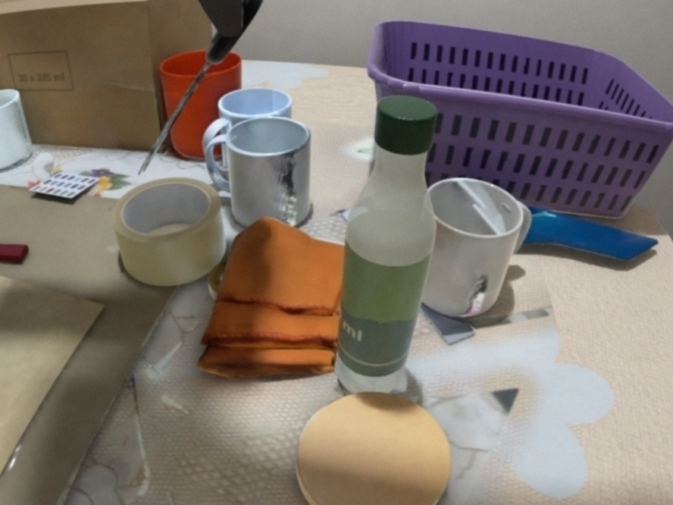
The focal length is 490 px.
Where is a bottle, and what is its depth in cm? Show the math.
Pixel: (367, 324)
Edges: (343, 266), (427, 277)
Size in the image = sqrt((427 - 343)^2 + (277 - 266)^2) = 85 px
True size: about 4.6 cm
Depth = focal length * true size / size in the image = 490 * 4.6 / 85 = 26.5 cm
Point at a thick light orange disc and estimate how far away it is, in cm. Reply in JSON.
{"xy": [373, 438], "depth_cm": 27.1}
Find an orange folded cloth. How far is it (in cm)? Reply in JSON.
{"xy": [269, 321], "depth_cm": 33.1}
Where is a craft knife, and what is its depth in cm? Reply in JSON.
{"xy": [14, 255], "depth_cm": 39.3}
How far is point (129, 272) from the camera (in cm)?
39.7
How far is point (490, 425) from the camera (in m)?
0.295
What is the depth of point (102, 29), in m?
0.493
